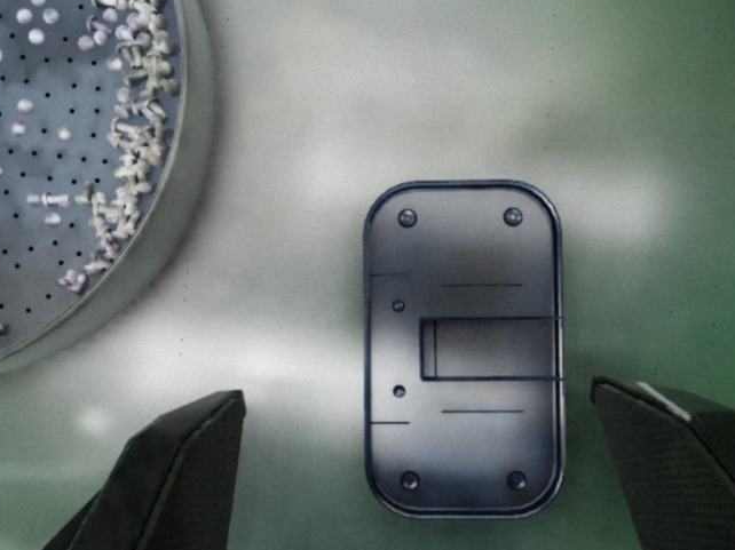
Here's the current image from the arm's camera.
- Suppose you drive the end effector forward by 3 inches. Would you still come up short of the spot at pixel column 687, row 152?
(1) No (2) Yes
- 1
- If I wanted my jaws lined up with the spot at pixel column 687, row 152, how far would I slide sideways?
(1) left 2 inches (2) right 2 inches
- 2
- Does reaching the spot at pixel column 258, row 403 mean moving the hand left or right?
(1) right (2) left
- 2
